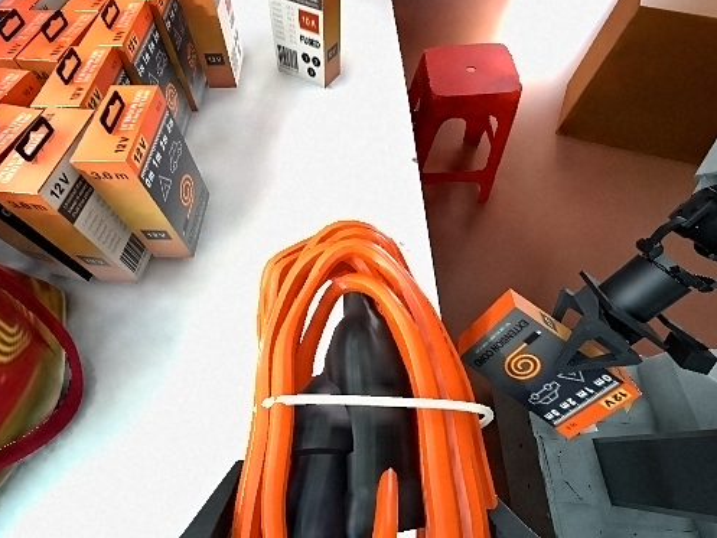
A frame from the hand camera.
I need the approach-axis distance from the fingertips to the extension cord box at column 530, row 351. Answer: 28.0 cm
I need the approach-axis distance from the fingertips to the upright box at column 51, row 192. Answer: 20.8 cm
sideways and vertical correction to aim the gripper at the upright box at column 51, row 192? Answer: 23.8 cm to the left, then 5.6 cm up
How far do I need to slide sideways to line up with the extension cord box at column 530, row 351? Answer: 24.5 cm to the right
